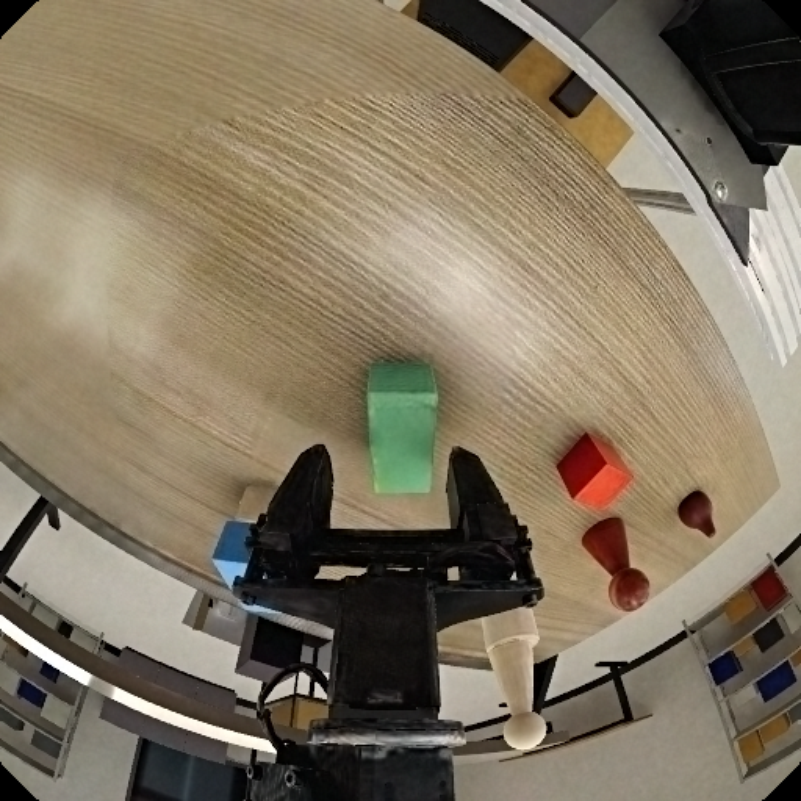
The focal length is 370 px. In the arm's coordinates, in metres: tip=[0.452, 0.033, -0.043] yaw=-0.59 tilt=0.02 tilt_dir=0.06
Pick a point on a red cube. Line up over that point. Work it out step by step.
Red cube: at (595, 460)
Spot straight below the gripper: (390, 451)
Gap right in the image: about 0.112 m
Gap up in the image: about -0.019 m
Image right, in the arm's axes = (cos(yaw), sin(yaw)) = (cos(-0.59), sin(-0.59)) = (0.831, -0.556)
Image up, in the arm's axes = (-sin(yaw), cos(yaw)) = (0.556, 0.831)
Move = gap right * image right + gap up * image up = 0.112 * (0.831, -0.556) + (-0.019) * (0.556, 0.831) = (0.083, -0.078) m
Target = tip + move = (0.452, 0.033) + (0.083, -0.078) = (0.535, -0.045) m
Length of the move = sqrt(0.083^2 + (-0.078)^2) = 0.114 m
Already lined up (within 0.02 m)? 0.114 >= 0.02, so no
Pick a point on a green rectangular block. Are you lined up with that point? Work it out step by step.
Green rectangular block: at (402, 448)
Spot straight below the gripper: (390, 451)
Gap right in the image: about 0.005 m
Gap up in the image: about 0.001 m
Image right, in the arm's axes = (cos(yaw), sin(yaw)) = (cos(-0.59), sin(-0.59)) = (0.831, -0.556)
Image up, in the arm's axes = (-sin(yaw), cos(yaw)) = (0.556, 0.831)
Move = gap right * image right + gap up * image up = 0.005 * (0.831, -0.556) + 0.001 * (0.556, 0.831) = (0.005, -0.002) m
Target = tip + move = (0.452, 0.033) + (0.005, -0.002) = (0.457, 0.031) m
Length of the move = sqrt(0.005^2 + (-0.002)^2) = 0.005 m
Lined up (within 0.02 m)? 0.005 < 0.02, so yes
